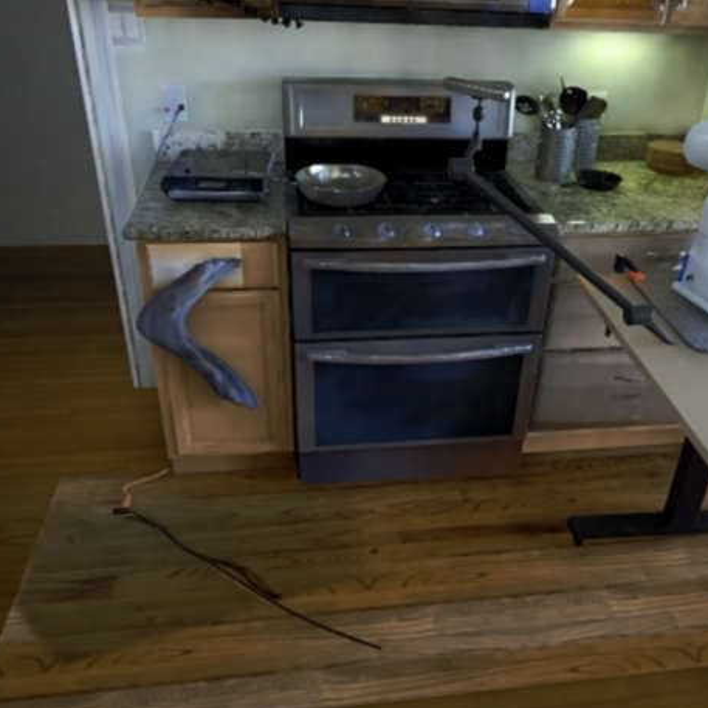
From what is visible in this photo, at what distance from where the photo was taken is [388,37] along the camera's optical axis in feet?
7.954

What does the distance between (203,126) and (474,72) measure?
36.99 inches

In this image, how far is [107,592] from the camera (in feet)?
6.903

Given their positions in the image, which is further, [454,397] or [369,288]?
[454,397]

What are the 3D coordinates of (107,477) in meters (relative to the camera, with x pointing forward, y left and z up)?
(2.526, 0.821, -0.416)

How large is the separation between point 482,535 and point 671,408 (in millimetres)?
1068

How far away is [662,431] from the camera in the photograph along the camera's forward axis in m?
2.662

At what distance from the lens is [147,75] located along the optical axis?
2427 mm

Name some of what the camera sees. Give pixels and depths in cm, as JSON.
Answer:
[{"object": "oven door", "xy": [454, 367], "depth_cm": 225.9}]

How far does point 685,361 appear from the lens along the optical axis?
1.480m

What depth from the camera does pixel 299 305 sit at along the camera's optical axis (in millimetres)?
2106

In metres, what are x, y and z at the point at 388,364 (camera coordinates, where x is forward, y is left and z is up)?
(2.230, -0.106, -0.033)

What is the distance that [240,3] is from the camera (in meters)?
2.008

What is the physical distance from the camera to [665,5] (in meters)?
2.126

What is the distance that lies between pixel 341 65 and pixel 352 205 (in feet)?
2.094

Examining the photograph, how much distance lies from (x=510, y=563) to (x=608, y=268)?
945mm

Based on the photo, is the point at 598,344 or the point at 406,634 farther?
the point at 598,344

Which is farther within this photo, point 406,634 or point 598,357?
point 598,357
